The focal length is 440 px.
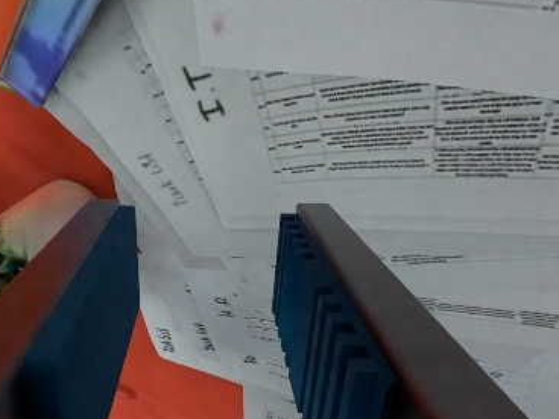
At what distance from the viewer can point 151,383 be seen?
27.03 inches

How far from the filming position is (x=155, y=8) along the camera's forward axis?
8.82 inches

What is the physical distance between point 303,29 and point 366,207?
0.11 meters

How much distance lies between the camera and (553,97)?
0.21 metres

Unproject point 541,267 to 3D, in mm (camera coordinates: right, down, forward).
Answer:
(140, 36, 275)

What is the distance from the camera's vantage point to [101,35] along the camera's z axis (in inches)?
9.26

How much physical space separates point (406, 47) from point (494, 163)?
0.238 ft

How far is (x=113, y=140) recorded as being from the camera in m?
0.28

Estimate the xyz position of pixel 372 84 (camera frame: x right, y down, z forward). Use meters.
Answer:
(0.040, -0.057, 0.229)

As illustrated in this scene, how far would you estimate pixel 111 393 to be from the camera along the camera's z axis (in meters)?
0.06

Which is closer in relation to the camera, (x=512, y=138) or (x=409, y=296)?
(x=409, y=296)

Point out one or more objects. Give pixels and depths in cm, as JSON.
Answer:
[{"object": "white sheet", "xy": [113, 88], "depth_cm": 25.5}, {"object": "green plant", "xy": [23, 239], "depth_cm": 30.7}]

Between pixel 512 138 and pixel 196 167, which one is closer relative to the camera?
pixel 512 138

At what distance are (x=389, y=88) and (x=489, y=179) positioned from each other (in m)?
0.07

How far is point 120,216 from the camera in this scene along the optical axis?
70 mm

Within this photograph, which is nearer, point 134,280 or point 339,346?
point 339,346

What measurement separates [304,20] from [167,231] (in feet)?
0.68

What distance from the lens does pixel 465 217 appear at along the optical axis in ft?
0.87
